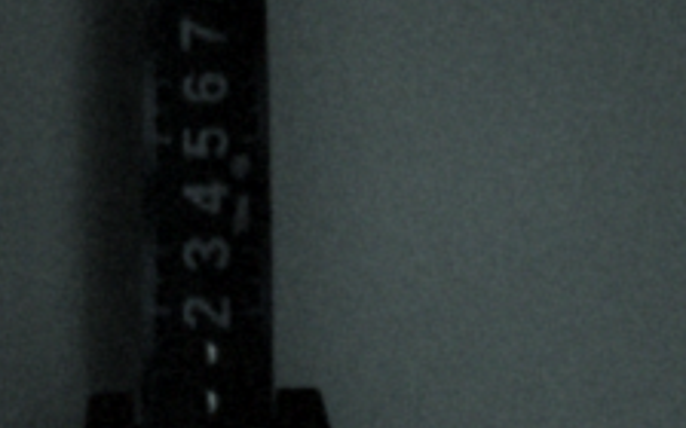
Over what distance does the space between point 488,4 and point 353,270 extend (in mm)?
65

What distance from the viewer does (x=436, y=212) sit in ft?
0.74

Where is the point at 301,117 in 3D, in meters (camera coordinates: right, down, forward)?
(-0.009, -0.020, 0.227)

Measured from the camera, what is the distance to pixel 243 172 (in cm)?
18.9

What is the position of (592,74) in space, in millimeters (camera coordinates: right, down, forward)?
(51, -29, 241)

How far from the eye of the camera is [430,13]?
0.24 metres

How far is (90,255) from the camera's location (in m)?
0.21

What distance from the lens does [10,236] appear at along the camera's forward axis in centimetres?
21.0

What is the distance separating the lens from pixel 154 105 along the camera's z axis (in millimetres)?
188

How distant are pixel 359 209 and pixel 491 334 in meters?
0.04

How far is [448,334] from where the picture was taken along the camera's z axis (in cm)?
22.1

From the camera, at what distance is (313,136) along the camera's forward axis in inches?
8.92

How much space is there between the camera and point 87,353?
0.21 m

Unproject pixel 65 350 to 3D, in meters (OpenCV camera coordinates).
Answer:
(-0.053, 0.026, 0.207)
